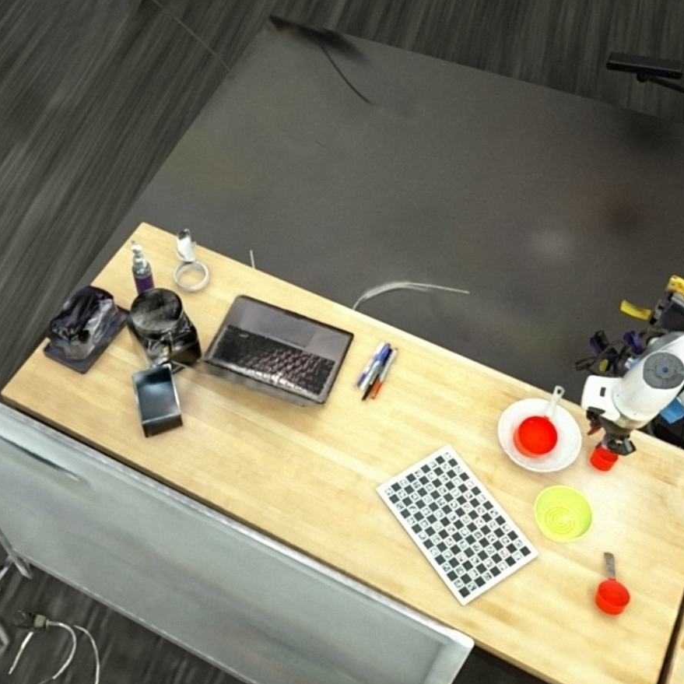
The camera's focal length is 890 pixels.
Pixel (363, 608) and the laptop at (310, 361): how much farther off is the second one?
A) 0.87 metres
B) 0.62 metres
B) 0.62 metres

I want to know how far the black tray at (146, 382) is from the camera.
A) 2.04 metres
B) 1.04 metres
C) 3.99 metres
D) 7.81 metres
A) 2.04 metres

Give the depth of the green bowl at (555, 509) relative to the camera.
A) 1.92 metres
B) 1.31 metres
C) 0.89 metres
A) 1.92 metres

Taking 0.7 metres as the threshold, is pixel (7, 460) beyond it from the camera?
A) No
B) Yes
B) Yes

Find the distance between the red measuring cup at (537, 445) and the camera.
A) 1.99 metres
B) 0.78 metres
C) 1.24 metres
A) 1.99 metres

